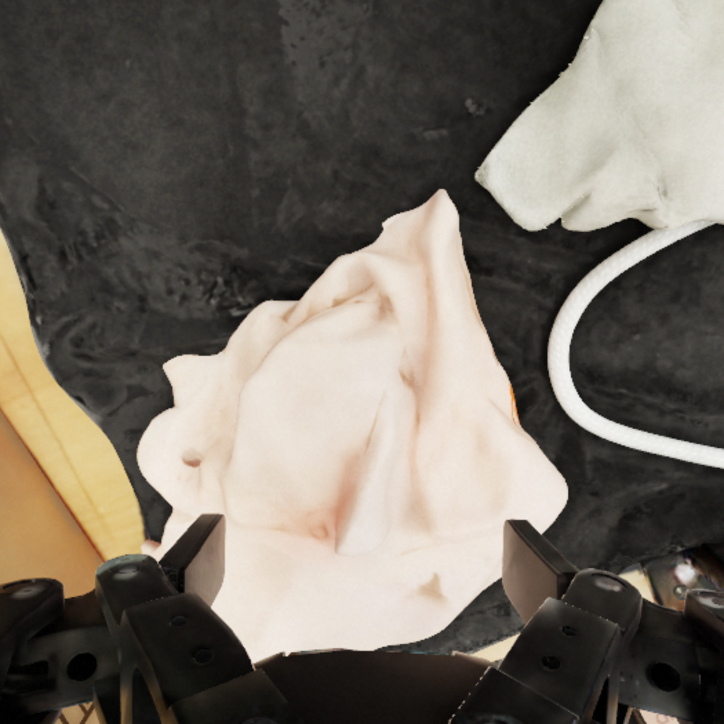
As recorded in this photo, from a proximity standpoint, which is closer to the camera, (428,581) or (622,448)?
(428,581)

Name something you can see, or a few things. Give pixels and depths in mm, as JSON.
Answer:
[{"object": "white rope", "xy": [566, 393], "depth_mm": 295}]

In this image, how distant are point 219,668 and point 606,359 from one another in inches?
11.96

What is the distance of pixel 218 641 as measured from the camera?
0.068m

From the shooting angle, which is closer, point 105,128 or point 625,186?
point 625,186

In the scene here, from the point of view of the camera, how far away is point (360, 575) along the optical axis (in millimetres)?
274

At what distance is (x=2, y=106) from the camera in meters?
0.274

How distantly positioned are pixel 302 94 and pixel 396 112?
0.058 metres

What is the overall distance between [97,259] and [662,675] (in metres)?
0.327

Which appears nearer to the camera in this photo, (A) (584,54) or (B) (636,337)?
(A) (584,54)

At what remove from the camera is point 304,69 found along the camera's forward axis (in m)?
0.273

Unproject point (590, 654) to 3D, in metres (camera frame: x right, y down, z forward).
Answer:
(0.035, 0.045, 0.074)

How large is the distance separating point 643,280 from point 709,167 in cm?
7.1

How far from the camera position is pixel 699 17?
0.784 ft

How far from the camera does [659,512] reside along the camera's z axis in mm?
314

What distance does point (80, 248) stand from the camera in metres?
0.289

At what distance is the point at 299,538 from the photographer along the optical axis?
261 millimetres

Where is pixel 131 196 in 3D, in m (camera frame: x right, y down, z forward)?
(-0.146, -0.106, 0.290)
